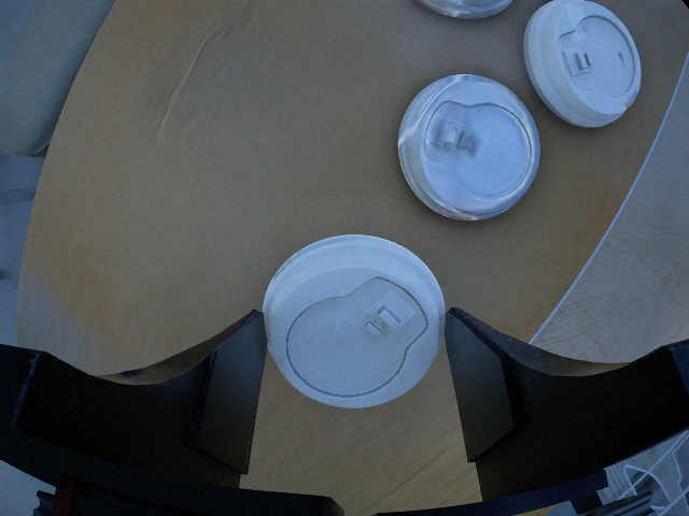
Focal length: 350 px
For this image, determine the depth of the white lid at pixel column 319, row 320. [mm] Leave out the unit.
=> 136
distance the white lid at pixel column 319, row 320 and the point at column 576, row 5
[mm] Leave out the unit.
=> 211
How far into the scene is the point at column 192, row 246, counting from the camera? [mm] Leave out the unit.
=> 196
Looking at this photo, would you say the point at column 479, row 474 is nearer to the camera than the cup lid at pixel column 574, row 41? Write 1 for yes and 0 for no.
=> 1
